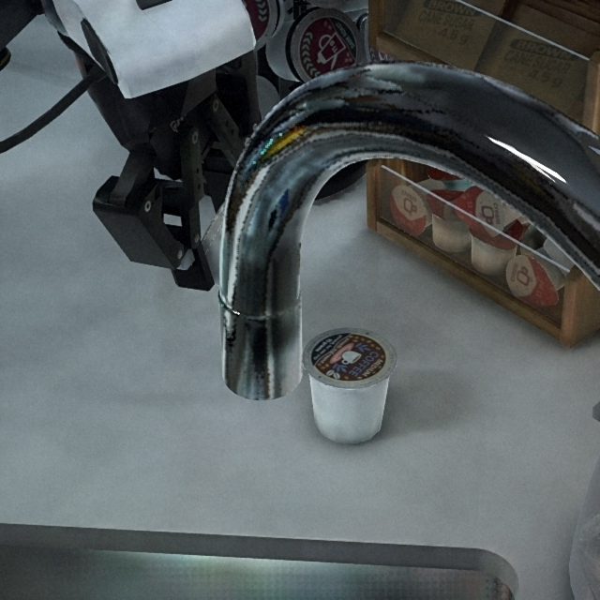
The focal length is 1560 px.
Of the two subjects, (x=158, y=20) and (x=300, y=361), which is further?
(x=158, y=20)

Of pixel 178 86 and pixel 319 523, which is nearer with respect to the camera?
pixel 178 86

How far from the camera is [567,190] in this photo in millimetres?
372

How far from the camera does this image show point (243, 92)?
84.1 cm

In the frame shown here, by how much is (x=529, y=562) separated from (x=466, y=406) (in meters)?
0.117

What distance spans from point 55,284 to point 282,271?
0.465 meters

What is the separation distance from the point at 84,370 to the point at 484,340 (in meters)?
0.231

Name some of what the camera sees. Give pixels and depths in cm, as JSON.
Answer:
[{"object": "white coffee pod", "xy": [335, 373], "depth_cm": 81.4}, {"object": "brown sugar packet", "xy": [562, 17], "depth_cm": 85.4}]

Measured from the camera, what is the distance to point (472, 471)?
823 mm

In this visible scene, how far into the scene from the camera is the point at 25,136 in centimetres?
70.1

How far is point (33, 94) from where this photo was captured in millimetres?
1135

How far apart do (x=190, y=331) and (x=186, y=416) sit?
7.5 cm

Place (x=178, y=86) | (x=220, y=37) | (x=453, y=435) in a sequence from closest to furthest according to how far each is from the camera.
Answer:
1. (x=220, y=37)
2. (x=178, y=86)
3. (x=453, y=435)

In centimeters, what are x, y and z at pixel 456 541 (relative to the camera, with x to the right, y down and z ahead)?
(7.8, 12.1, 78.3)

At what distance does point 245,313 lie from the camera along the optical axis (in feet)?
1.715

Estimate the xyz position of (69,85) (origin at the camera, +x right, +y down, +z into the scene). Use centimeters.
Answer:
(-16.9, -15.7, 114.5)

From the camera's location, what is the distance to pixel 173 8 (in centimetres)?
67.4

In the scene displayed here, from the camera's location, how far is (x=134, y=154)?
769mm
